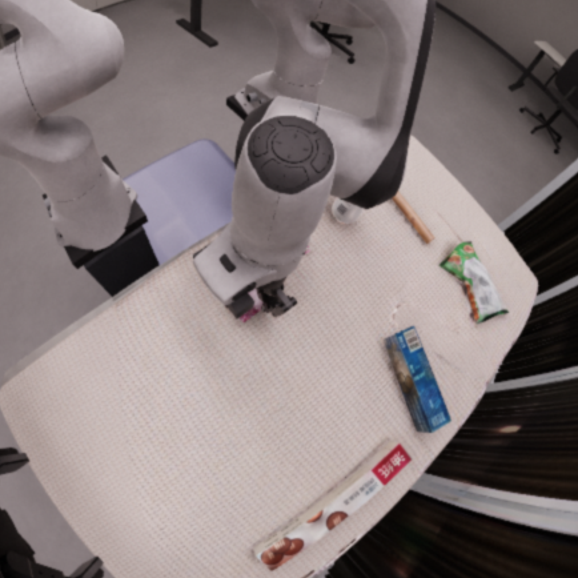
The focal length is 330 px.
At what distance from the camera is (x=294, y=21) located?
0.438 metres

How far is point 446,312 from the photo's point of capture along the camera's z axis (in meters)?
0.638

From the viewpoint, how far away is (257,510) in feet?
1.481

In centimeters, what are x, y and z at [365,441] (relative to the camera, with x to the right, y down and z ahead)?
(13.3, 26.9, 52.2)

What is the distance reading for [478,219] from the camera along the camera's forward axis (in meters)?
0.756

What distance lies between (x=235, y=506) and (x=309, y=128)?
53.8 cm

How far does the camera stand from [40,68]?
217 millimetres

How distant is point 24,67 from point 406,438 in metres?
0.783

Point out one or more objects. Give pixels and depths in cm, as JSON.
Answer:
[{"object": "brown wooden rolling pin", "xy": [430, 237], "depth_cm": 66.6}, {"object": "blue box", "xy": [436, 410], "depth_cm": 50.7}]

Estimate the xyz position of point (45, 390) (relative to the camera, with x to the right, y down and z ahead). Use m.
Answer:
(-0.427, 0.185, 0.446)

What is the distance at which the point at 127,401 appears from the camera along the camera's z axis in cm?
47.5

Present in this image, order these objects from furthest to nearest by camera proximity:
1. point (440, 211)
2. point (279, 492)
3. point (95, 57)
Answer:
point (440, 211) > point (279, 492) > point (95, 57)

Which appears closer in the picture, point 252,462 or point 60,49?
point 60,49

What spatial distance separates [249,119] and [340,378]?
0.437 metres

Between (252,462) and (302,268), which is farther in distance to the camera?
(302,268)

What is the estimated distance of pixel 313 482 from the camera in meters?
0.483

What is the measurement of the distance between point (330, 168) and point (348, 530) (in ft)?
1.865

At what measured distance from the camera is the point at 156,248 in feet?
3.205
